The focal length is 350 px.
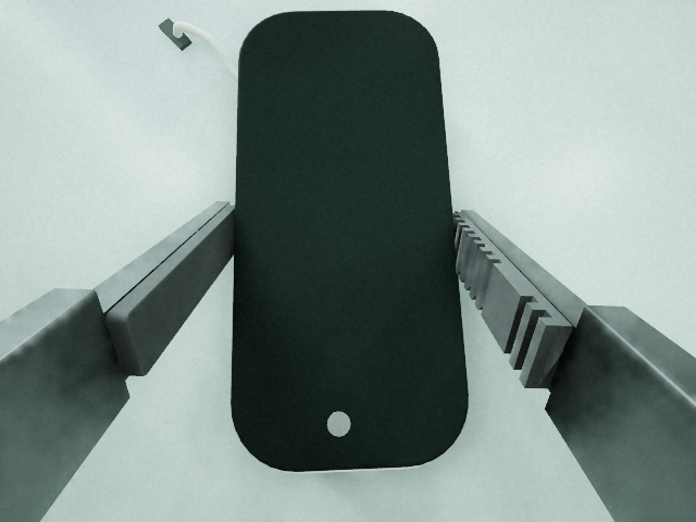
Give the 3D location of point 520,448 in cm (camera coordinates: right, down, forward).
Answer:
(5.4, 5.9, 10.8)

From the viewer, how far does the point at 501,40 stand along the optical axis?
0.133 meters

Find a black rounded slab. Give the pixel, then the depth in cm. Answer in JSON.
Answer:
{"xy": [355, 326], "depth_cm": 8.6}

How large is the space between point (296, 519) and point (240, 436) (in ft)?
0.142

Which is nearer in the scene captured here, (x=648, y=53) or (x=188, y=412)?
(x=188, y=412)

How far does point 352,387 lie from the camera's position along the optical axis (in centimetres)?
8.4

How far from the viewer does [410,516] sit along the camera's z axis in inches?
4.11

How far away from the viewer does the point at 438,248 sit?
9.0 cm

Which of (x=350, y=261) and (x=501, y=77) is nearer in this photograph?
(x=350, y=261)

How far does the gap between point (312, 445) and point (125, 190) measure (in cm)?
10.4

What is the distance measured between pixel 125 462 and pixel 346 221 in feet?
0.326

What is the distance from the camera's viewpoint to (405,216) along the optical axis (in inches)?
3.60

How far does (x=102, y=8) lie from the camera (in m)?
0.132

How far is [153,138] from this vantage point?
0.123 metres

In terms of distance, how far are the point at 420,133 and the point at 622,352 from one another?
0.239ft

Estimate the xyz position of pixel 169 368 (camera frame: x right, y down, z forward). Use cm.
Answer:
(-5.7, 3.4, 11.0)

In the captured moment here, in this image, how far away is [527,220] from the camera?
121 mm

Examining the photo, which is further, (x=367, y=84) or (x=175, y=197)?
(x=175, y=197)
